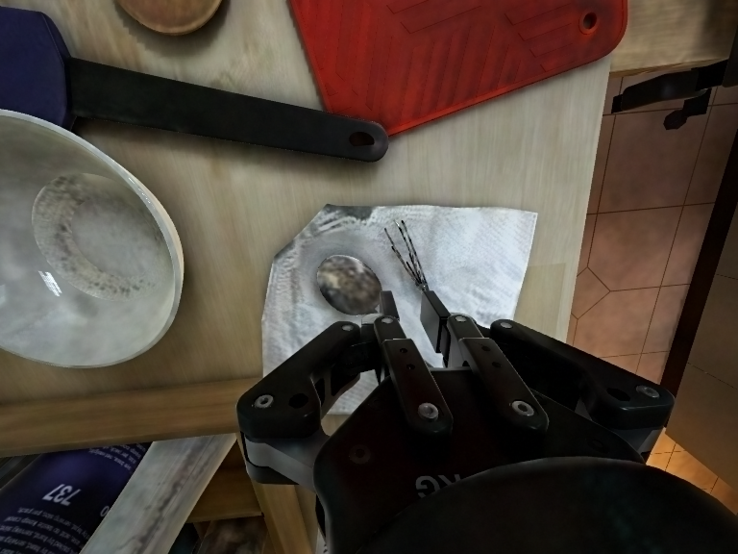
Quick one: depth of the metal spoon at (338, 273) in millimeters? Just the number.
200
If you measured straight from the metal spoon at (338, 273) to the spot at (702, 287) with a ruler, what would you get in millimeters? Just the number.
1802
Is the spot at (63, 319) more remote from the camera than the spot at (364, 459)? Answer yes or no.
yes
Can you tell if the spot at (349, 115) is closer to the camera than the small metal whisk at (420, 287)? Answer yes or no.
yes
